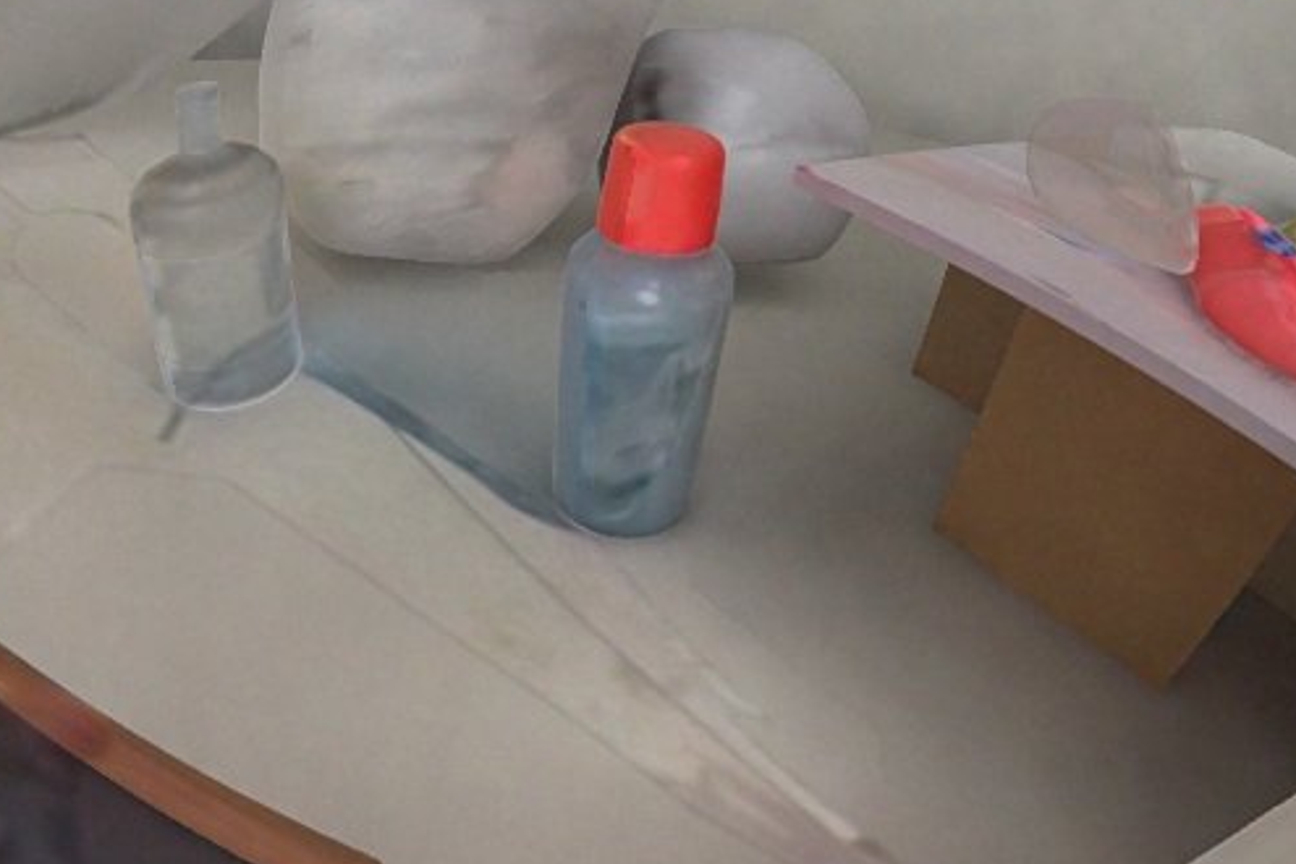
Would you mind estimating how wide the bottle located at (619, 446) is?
approximately 5.9 inches
